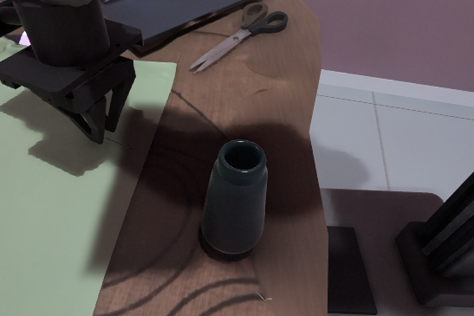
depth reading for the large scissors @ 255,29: 0.494 meters
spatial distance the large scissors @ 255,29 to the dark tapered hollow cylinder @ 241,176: 0.361 meters
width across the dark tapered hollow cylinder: 0.040 meters
